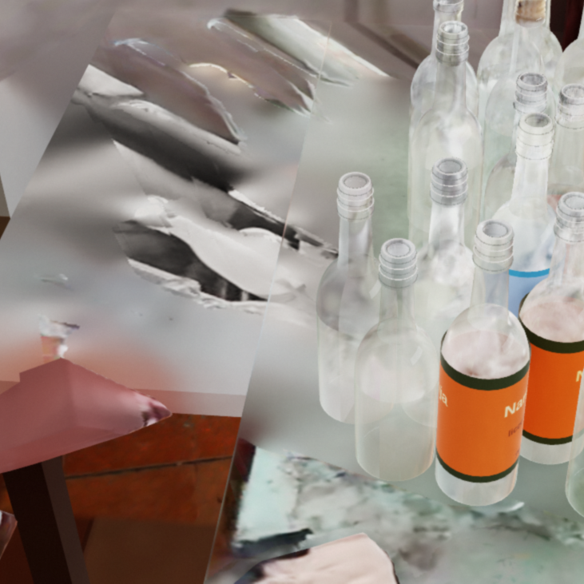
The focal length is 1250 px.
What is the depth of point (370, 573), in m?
0.99
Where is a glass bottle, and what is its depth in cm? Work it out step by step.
Position in the image: (476, 466)
Edges: (440, 360), (529, 364)
Span in pixels = sqrt((529 - 440)**2 + (364 - 360)**2) = 89 px
True span ~ 7.0 cm
Depth = focal length * true span / span in pixels = 1250 * 7.0 / 89 = 98.3 cm
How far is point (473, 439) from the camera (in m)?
1.01
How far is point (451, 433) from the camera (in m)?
1.01
